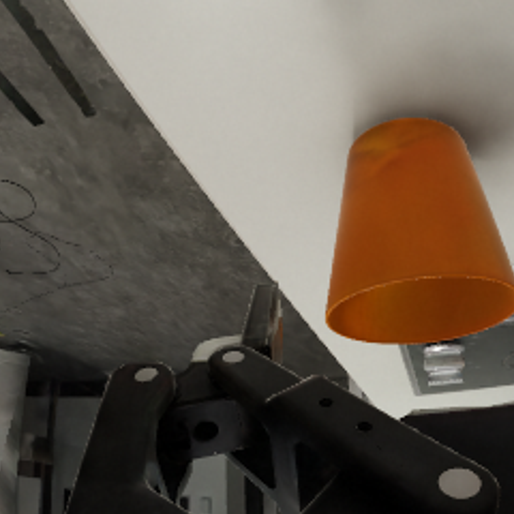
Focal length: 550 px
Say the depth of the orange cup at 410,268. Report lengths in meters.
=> 0.184 m
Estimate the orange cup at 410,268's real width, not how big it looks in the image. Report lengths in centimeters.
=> 6.4 cm
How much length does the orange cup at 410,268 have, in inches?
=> 4.0 in
